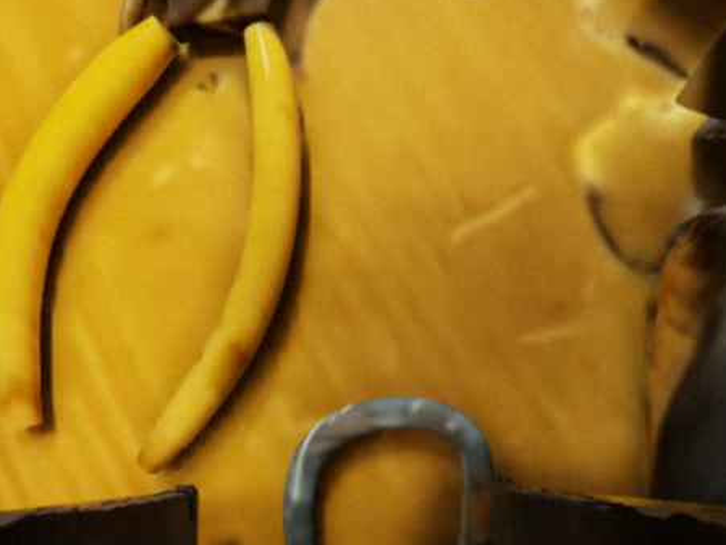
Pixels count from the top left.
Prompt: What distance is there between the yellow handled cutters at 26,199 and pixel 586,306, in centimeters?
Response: 9.5 centimeters

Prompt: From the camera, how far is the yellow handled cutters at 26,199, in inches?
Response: 3.2 inches

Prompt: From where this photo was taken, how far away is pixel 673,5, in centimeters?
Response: 8.7 centimeters

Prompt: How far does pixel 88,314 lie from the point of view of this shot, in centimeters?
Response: 8.8 centimeters

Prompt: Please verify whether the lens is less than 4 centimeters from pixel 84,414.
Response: No

